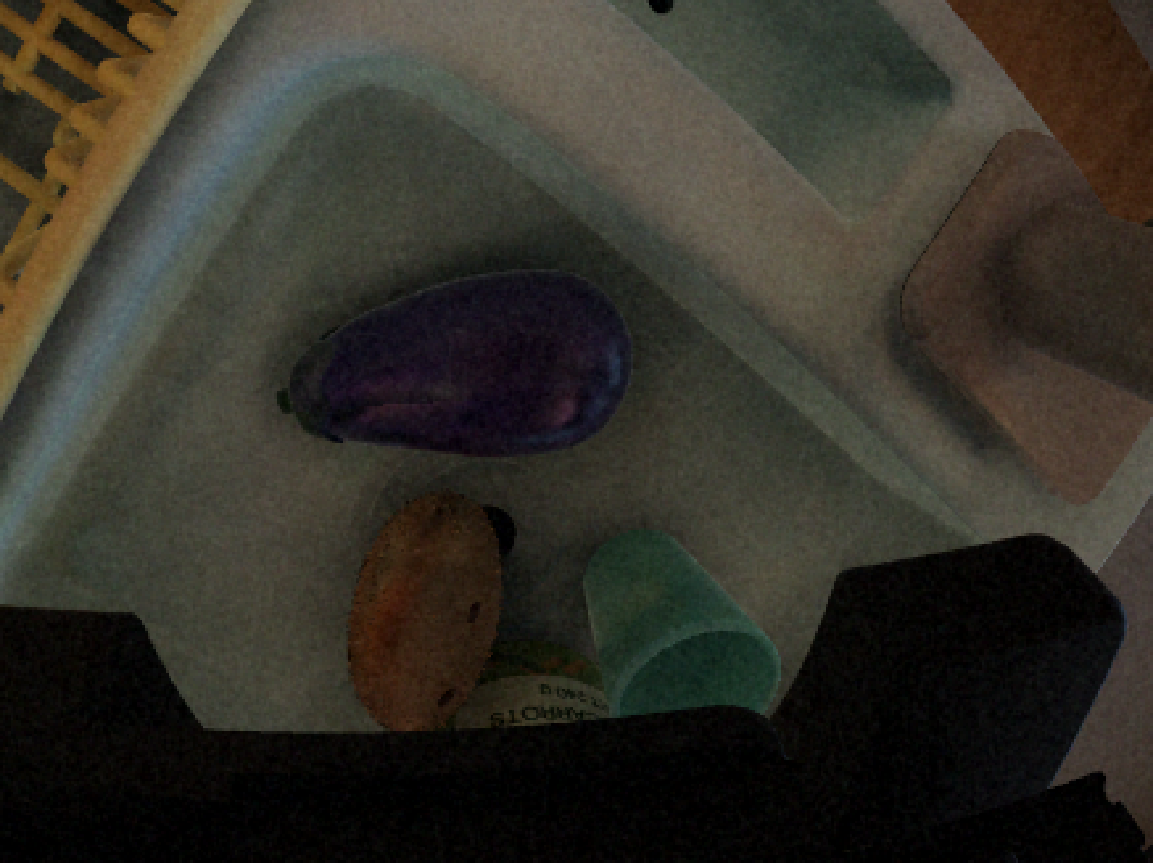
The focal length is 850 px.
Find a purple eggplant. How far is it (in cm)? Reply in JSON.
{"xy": [505, 378], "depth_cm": 16.1}
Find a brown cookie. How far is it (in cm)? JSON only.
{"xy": [410, 618], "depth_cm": 16.8}
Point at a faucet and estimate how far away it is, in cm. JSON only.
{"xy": [1090, 431], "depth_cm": 15.0}
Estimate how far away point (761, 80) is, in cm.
16.8
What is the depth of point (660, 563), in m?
0.195
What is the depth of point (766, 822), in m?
0.034
